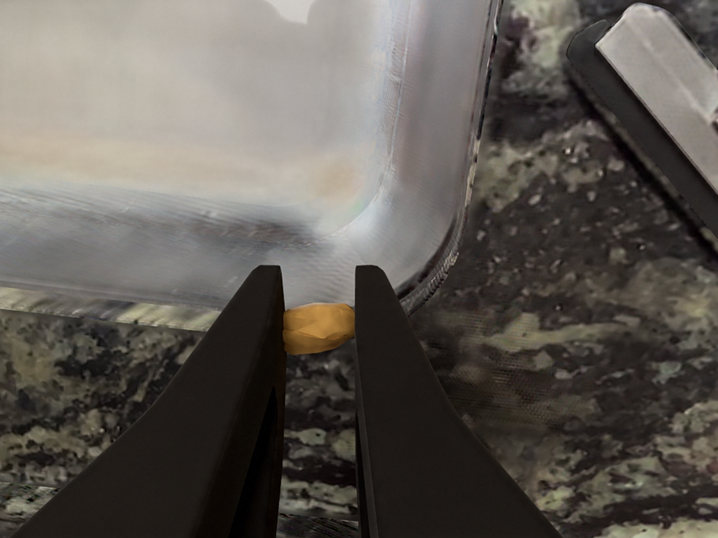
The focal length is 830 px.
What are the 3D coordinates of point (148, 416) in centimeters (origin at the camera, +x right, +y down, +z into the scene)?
(-1.8, 1.2, 6.9)

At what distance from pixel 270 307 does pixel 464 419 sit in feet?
1.011

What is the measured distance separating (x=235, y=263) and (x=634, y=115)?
206 mm

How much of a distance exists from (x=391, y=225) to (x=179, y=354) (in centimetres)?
12.3

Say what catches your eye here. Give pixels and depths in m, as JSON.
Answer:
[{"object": "silver squeegee", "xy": [644, 93], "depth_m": 0.320}]

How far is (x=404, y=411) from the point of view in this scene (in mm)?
70

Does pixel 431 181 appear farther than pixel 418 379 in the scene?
Yes

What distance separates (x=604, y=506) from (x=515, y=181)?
0.170 metres

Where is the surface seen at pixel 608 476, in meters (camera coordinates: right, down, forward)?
(0.119, 0.099, 0.395)

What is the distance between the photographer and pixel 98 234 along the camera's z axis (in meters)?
0.435

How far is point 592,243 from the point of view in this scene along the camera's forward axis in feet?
1.161

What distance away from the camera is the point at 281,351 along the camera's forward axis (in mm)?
103

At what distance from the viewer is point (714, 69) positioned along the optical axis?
324mm

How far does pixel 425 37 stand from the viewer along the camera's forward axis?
0.392 m

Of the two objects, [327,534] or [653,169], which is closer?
[653,169]

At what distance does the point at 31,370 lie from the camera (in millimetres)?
380

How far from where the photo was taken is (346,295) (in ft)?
1.315

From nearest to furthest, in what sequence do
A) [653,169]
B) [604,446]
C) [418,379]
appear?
1. [418,379]
2. [653,169]
3. [604,446]
